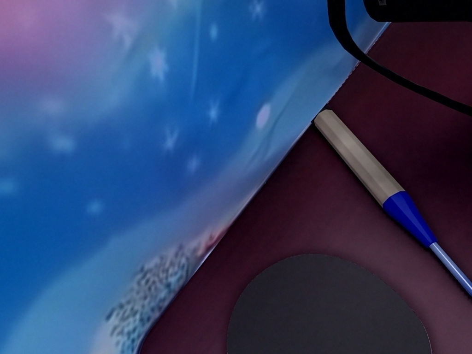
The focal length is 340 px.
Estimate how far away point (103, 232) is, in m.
0.237
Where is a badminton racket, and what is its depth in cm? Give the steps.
Pixel: (353, 150)
Edges: (386, 211), (406, 193)
Apparent span = √((406 − 386)² + (211 − 193)²) = 27 px
Actual span ≈ 2.5 cm
Distance = focal length × actual span / apparent span = 340 × 2.5 / 27 = 31.5 cm
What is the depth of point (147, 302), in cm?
32.9
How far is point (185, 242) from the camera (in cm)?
33.0
